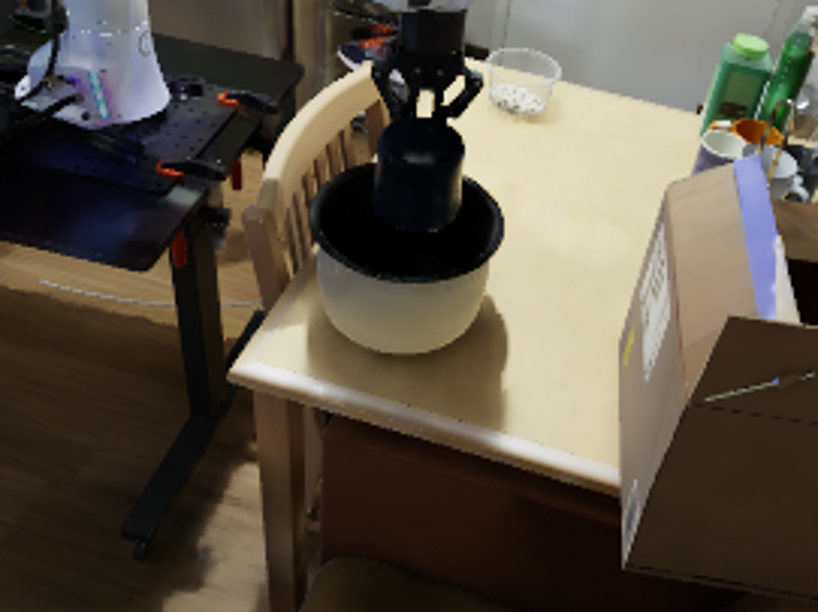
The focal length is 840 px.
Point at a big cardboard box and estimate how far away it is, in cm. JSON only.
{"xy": [710, 435], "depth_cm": 72.5}
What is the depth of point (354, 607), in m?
1.096
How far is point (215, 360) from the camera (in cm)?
169.2
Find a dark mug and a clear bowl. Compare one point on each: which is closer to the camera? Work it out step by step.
Dark mug: at (412, 167), depth ≈ 90.7 cm
Clear bowl: at (511, 73), depth ≈ 161.1 cm
Compare the depths: 90.7 < 161.1
Closer: dark mug
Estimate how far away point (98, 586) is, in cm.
155.6
